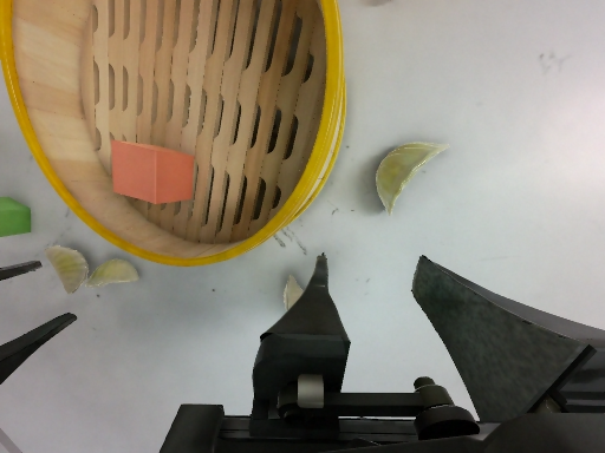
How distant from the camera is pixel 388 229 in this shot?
0.548ft

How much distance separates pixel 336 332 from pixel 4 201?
419 mm

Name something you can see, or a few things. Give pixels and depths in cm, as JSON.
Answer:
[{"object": "salmon pink cube", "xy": [149, 166], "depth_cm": 12.8}, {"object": "yellow green dumpling", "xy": [405, 155], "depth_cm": 13.2}, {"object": "bamboo steamer", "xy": [137, 78], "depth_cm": 15.2}]

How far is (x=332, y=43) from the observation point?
8.8 cm

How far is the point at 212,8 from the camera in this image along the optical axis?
0.429 feet

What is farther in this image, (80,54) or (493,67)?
(80,54)

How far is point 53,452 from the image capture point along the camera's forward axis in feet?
1.330

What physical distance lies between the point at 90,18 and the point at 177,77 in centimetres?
8.1

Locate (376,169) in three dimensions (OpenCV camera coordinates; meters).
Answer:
(0.058, -0.045, 0.158)

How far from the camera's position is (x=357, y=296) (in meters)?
0.187

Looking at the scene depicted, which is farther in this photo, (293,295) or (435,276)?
(293,295)

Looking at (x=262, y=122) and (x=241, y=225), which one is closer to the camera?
(x=262, y=122)

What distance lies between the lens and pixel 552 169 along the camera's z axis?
135 mm

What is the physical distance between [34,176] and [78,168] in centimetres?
15.4

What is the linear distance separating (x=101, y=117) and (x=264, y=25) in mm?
154

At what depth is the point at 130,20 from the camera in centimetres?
14.3

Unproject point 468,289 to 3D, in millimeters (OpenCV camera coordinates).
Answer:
(71, 27, 85)

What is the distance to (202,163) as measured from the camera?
15.7 cm
